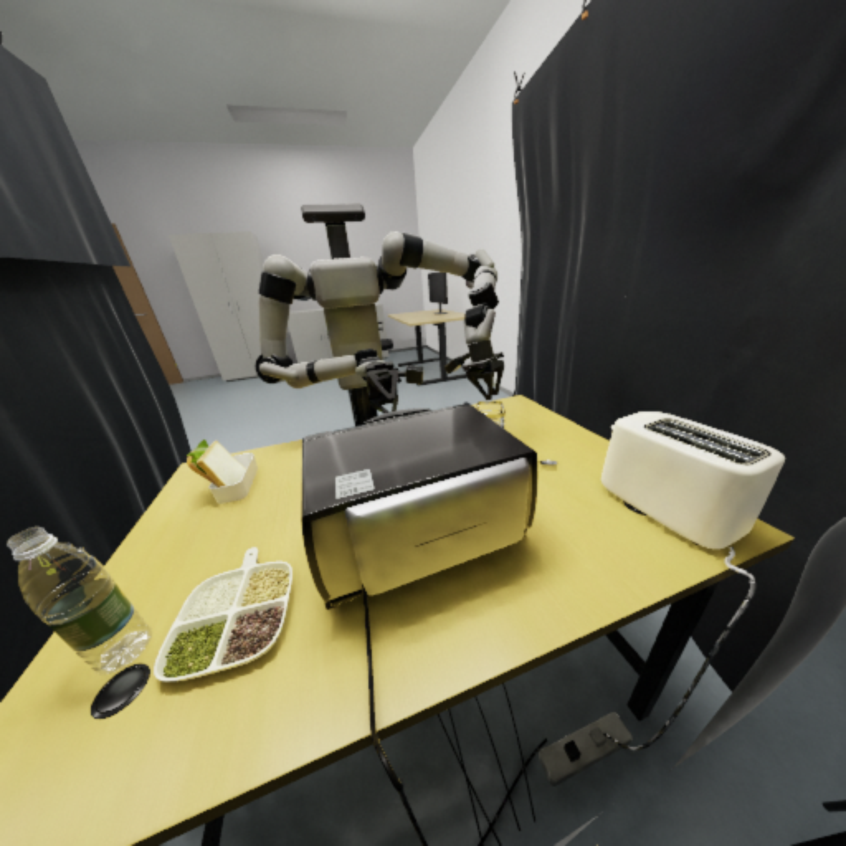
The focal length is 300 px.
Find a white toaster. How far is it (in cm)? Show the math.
Pixel: (665, 450)
Endpoints: (670, 528), (704, 424)
Apparent span = sqrt((704 - 670)^2 + (528 - 424)^2) = 109 px
Actual span: about 20.0 cm
Depth = focal length * actual span / apparent span = 300 * 20.0 / 109 = 55.0 cm
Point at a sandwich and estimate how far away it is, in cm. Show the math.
Pixel: (225, 468)
Endpoints: (204, 477), (227, 452)
Apparent span = sqrt((227 - 204)^2 + (477 - 452)^2) = 34 px
Actual span: about 8.8 cm
Depth = focal length * actual span / apparent span = 300 * 8.8 / 34 = 77.6 cm
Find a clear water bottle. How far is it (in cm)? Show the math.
Pixel: (86, 605)
Endpoints: (14, 535), (136, 658)
Apparent span = sqrt((136 - 14)^2 + (658 - 535)^2) = 173 px
Actual span: about 22.2 cm
Depth = focal length * actual span / apparent span = 300 * 22.2 / 173 = 38.5 cm
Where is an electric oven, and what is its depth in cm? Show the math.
Pixel: (446, 498)
Endpoints: (302, 527), (536, 454)
Apparent span = sqrt((536 - 302)^2 + (527 - 454)^2) = 245 px
Actual span: about 34.9 cm
Depth = focal length * actual span / apparent span = 300 * 34.9 / 245 = 42.7 cm
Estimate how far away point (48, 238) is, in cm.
108.0
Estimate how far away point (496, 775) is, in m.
0.766
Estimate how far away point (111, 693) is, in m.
0.387
